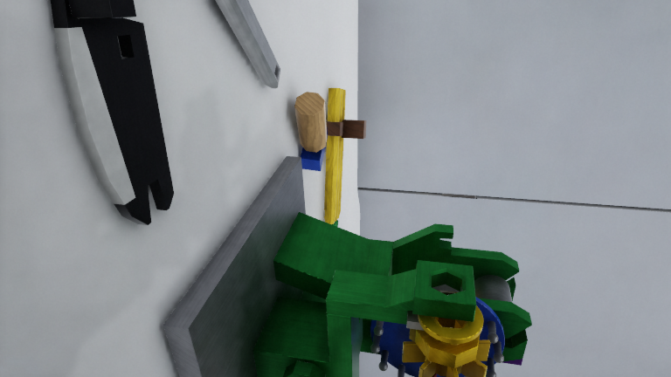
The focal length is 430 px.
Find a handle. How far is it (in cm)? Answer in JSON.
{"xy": [312, 159], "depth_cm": 29.9}
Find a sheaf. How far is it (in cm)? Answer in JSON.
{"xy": [336, 125], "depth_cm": 37.1}
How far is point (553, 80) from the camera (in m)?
0.51
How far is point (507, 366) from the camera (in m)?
0.70
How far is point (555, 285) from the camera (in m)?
0.62
